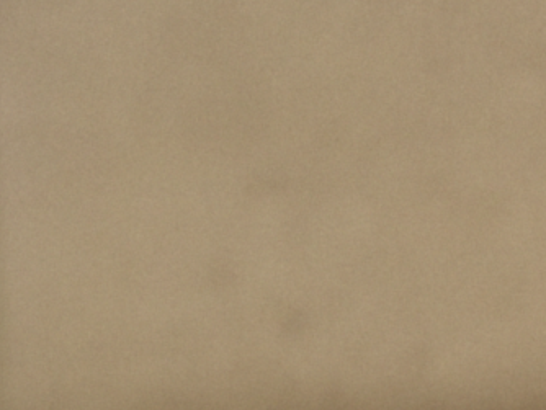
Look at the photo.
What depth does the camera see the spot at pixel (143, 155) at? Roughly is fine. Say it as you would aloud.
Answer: thirteen centimetres
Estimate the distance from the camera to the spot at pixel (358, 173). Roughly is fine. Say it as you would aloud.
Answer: fourteen centimetres
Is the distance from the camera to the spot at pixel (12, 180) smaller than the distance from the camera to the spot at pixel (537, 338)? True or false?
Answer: true
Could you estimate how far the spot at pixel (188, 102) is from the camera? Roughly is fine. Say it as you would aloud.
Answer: thirteen centimetres
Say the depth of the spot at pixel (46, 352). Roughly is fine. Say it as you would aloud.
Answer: thirteen centimetres
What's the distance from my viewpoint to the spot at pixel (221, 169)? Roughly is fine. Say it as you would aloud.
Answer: thirteen centimetres
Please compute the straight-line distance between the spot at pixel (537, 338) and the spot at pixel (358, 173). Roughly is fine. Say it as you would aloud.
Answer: four centimetres
